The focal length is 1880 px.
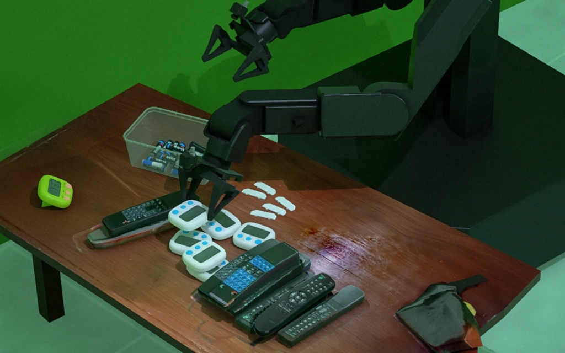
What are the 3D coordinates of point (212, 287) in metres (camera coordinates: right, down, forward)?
(-0.129, 0.205, 3.470)

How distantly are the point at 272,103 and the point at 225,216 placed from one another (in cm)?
24.8

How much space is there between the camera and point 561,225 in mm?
3976

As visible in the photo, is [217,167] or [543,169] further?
[543,169]

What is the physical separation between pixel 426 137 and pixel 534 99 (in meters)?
0.28

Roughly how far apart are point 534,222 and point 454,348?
2.055 feet

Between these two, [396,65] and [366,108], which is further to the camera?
[396,65]

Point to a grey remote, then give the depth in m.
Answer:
[352, 297], 3.461 m

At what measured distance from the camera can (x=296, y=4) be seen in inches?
155.07

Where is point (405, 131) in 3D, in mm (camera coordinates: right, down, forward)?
(264, -96, 4040)

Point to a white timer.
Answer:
[182, 217]

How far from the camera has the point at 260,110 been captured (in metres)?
3.59

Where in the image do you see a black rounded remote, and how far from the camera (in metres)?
[269,326], 3.380 metres

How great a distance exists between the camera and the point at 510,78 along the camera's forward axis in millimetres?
4198

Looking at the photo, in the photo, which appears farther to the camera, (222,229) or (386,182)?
(386,182)

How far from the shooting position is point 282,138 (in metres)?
4.09

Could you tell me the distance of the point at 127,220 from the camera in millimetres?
3621

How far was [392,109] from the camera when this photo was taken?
11.705 ft

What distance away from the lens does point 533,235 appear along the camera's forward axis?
3.93 m

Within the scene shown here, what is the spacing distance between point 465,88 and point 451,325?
2.367ft
